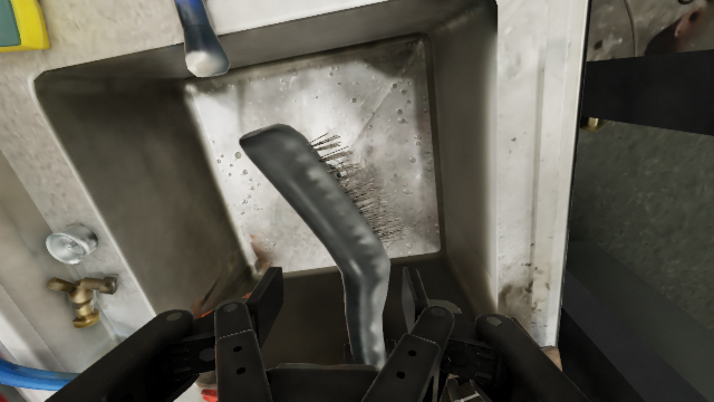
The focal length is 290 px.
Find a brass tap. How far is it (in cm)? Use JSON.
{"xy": [87, 313], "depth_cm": 39.9}
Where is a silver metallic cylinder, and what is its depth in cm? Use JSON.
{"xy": [68, 243], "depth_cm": 36.6}
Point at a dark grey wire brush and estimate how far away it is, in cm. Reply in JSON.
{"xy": [275, 155], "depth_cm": 13.2}
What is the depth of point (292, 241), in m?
0.72
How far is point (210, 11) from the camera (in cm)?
28.8
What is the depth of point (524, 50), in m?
0.29
